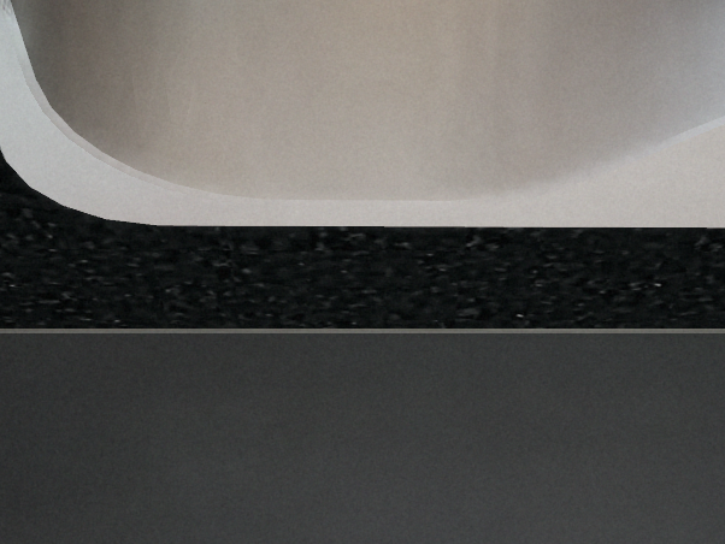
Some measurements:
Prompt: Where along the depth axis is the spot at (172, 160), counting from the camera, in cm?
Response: 52.4 centimeters

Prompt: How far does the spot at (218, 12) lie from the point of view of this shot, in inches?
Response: 21.9 inches

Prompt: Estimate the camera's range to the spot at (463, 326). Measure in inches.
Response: 24.3 inches

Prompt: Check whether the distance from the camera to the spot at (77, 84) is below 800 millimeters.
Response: yep

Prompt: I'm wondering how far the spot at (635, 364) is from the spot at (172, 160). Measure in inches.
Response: 8.1 inches

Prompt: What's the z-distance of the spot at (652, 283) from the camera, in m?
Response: 0.586 meters

